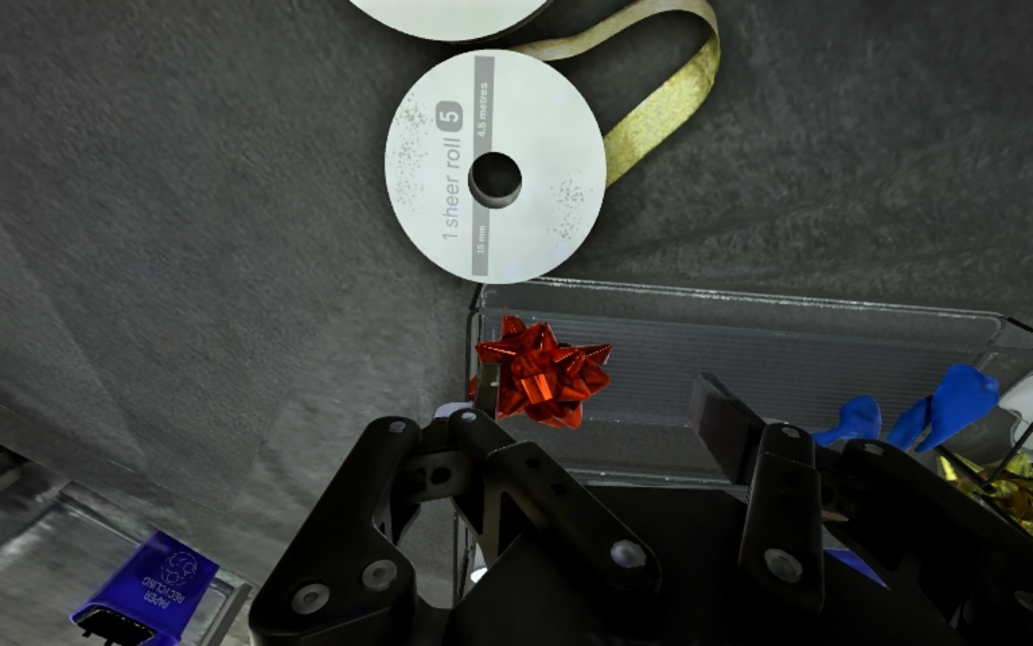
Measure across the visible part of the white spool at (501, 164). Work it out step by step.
Actual size ≈ 12.0 cm
Endpoints: (390, 198), (700, 104)
Size in pixels = sqrt((700 - 390)^2 + (198 - 104)^2) = 324 px
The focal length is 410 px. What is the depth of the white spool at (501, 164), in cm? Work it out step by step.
Depth = focal length * actual size / size in pixels = 410 * 12.0 / 324 = 15.2 cm
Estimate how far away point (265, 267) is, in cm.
19.6
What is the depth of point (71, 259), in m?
0.197
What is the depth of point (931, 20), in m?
0.143
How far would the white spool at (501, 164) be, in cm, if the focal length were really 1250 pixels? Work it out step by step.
Depth = focal length * actual size / size in pixels = 1250 * 12.0 / 324 = 46.3 cm
